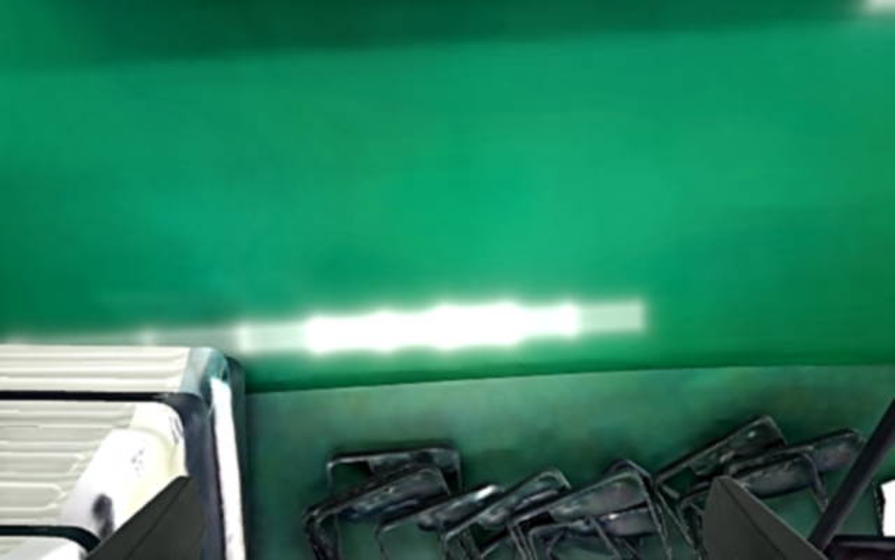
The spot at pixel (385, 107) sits 0.29 m from the gripper's fingertips.
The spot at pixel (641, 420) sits 0.31 m from the gripper's fingertips.
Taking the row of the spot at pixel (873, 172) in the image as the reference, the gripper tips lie below it.
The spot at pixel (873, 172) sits 0.36 m from the gripper's fingertips.
